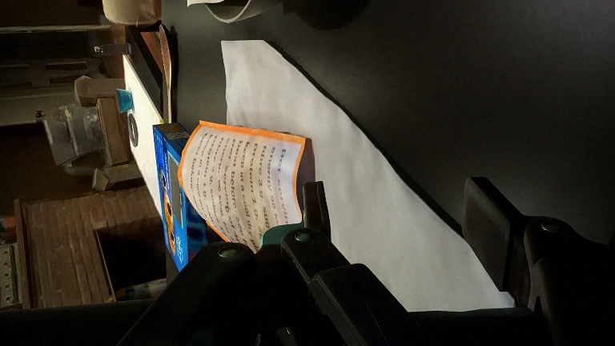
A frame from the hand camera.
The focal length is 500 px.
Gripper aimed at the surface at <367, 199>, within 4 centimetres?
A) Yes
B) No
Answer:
B
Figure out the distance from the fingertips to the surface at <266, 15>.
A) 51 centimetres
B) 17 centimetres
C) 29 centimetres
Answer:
C
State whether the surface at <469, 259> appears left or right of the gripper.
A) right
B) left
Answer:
A
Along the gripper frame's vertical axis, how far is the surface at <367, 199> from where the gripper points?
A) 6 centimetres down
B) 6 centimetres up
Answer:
A
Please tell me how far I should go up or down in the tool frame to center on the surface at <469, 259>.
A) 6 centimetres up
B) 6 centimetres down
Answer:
B
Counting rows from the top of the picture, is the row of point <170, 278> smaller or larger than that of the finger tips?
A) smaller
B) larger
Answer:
B
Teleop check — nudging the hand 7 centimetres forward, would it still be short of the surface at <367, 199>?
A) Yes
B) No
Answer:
A
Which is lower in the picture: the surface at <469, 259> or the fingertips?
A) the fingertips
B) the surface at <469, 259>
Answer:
B
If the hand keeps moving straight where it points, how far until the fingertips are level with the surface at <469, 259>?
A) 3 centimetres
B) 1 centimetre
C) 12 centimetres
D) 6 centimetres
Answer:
D
